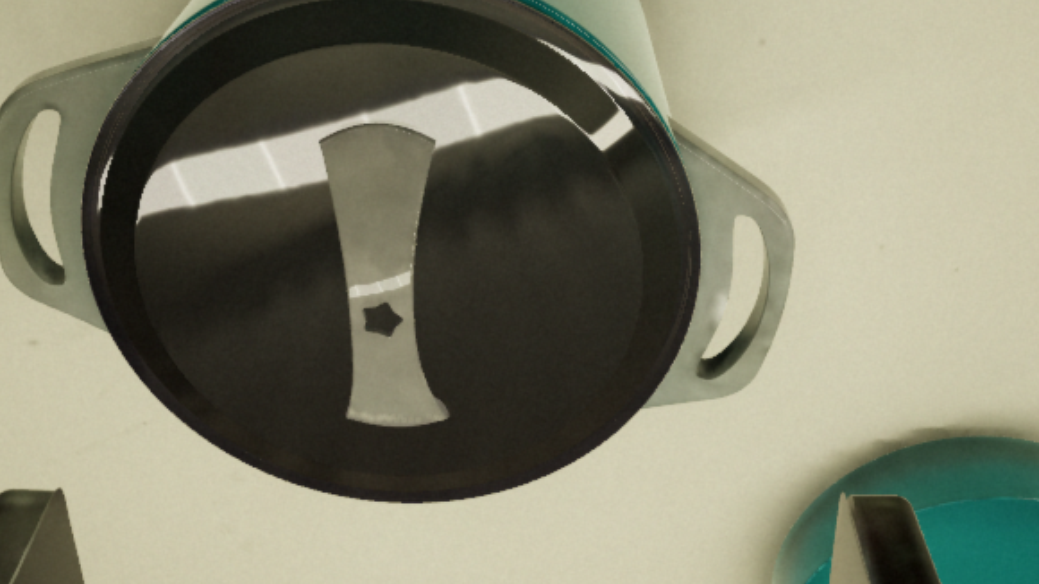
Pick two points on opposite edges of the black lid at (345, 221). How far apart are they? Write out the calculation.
Real size: about 11.3 cm
Opposite edges: (95, 138), (686, 335)
Apparent size = sqrt((686 - 95)^2 + (335 - 138)^2) = 623 px
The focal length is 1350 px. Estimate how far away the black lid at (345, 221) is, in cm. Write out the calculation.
Depth = focal length * real size / apparent size = 1350 * 11.3 / 623 = 24.5 cm
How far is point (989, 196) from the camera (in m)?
0.337
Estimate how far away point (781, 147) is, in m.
0.331
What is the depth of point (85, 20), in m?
0.316
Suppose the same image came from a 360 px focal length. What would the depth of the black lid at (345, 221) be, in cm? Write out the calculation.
Depth = focal length * real size / apparent size = 360 * 11.3 / 623 = 6.5 cm
